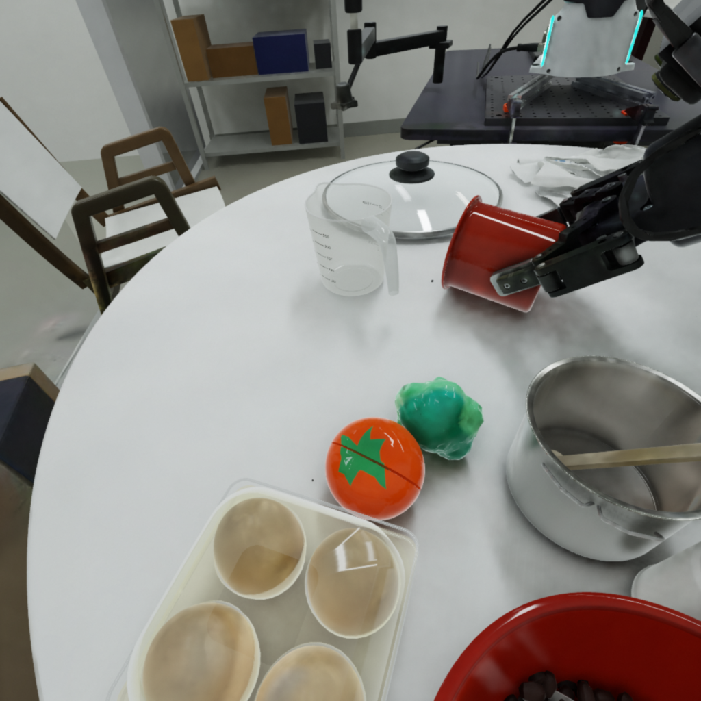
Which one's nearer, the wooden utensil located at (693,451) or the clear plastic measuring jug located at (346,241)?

The wooden utensil

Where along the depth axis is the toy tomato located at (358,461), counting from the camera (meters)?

0.213 m

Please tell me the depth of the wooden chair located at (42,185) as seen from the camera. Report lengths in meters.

1.135 m

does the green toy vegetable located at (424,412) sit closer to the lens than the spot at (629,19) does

Yep

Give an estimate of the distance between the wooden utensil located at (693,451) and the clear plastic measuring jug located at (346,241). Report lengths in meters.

0.272 m

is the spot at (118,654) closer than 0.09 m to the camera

Nope

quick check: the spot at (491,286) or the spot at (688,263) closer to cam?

The spot at (491,286)

